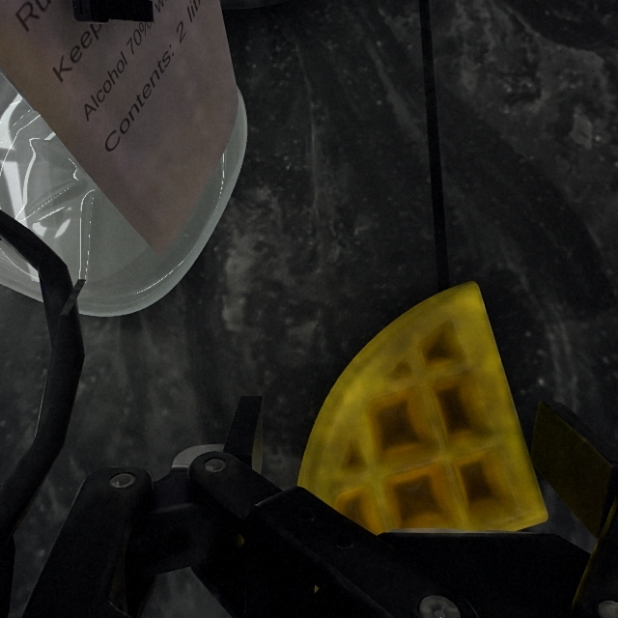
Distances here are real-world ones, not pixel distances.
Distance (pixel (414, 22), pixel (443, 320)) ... 15.0 centimetres.
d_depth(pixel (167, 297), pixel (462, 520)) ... 5.3 centimetres.
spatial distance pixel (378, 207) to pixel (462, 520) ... 12.3 centimetres.
